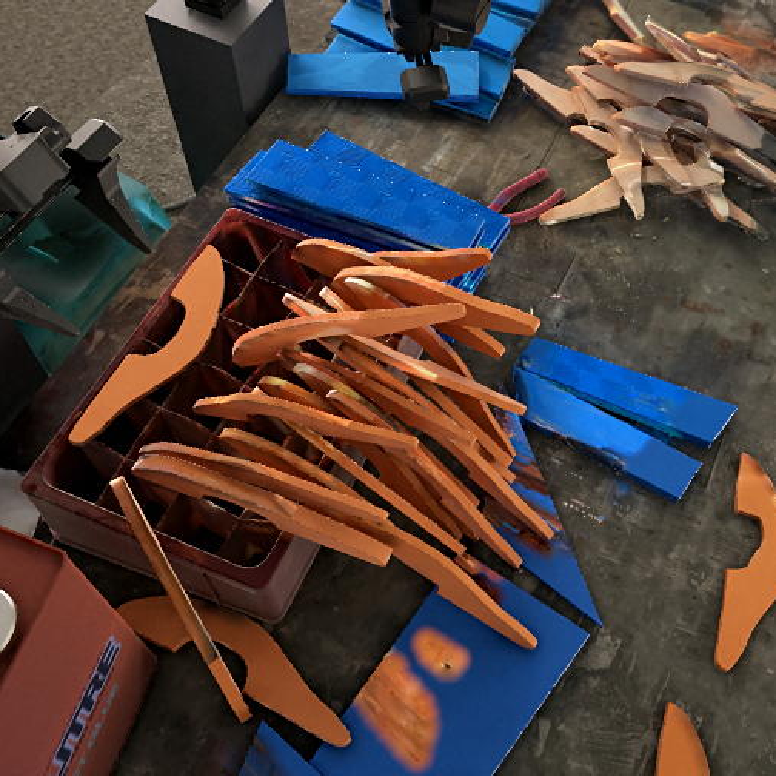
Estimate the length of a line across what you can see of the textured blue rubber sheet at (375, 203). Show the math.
Physical size ≈ 29.7 cm
Edge pixels: (257, 164), (480, 238)
Size in the image = √((480 - 257)² + (238 - 164)²) = 235 px
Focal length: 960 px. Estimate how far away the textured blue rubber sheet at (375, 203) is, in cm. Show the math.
Depth = focal length · physical size / size in the image = 960 · 29.7 / 235 = 121.3 cm
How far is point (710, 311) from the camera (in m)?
1.316
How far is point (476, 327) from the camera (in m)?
1.041
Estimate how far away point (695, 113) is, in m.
1.477
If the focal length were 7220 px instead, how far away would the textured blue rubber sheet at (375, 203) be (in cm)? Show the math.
Depth = focal length · physical size / size in the image = 7220 · 29.7 / 235 = 912.5 cm
